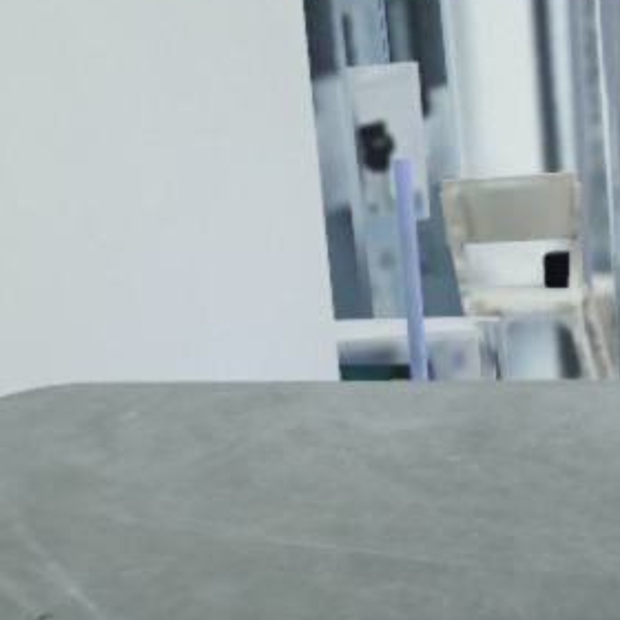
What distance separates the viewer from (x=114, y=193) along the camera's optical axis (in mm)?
967

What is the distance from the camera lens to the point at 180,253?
3.510ft

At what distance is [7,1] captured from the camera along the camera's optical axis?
2.773 ft

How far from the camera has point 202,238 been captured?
1.11 m

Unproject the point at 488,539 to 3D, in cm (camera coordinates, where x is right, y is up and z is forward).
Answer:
(7.6, -9.9, 42.8)

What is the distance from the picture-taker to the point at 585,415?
590 mm

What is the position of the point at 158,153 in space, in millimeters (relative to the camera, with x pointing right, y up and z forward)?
(-146, 154, 1037)

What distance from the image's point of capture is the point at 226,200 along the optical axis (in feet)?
3.82

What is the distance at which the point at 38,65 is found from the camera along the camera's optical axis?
877 mm

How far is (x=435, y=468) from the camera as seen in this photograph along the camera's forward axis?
0.53 meters

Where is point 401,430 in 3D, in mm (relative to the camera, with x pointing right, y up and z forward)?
(55, -72, 603)

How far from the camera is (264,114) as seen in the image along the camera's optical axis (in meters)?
1.26

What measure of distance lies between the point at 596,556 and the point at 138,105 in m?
0.73
